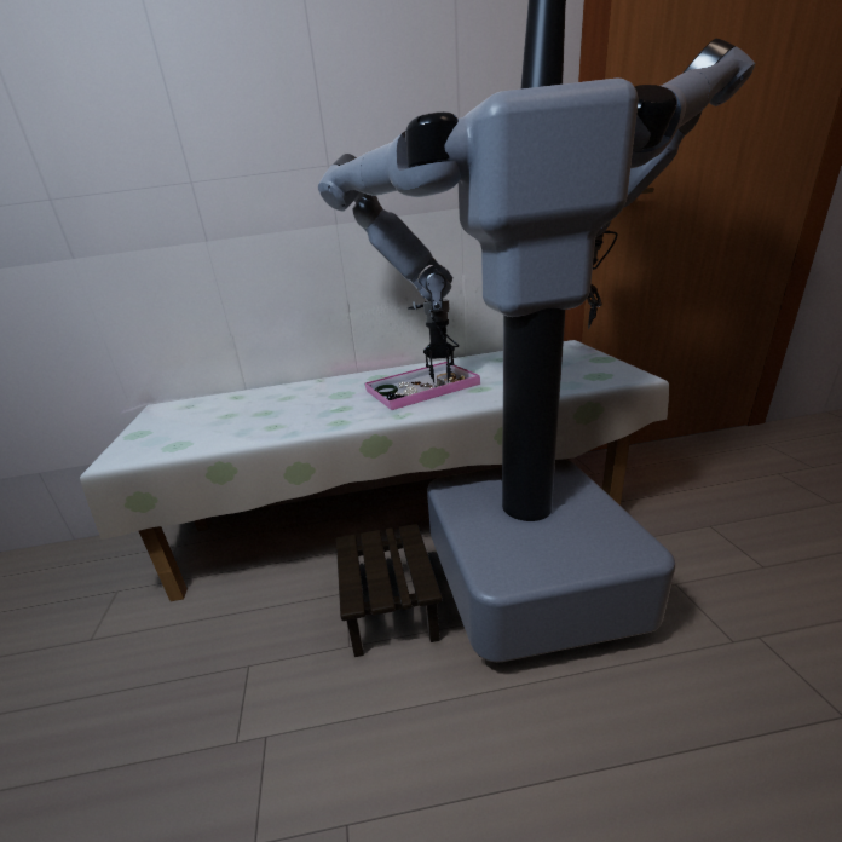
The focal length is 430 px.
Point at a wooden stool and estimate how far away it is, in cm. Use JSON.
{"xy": [374, 577], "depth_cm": 113.3}
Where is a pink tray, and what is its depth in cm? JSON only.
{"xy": [432, 392], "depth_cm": 129.0}
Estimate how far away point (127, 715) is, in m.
1.068
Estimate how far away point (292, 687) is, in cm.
108.2
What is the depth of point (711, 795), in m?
0.799
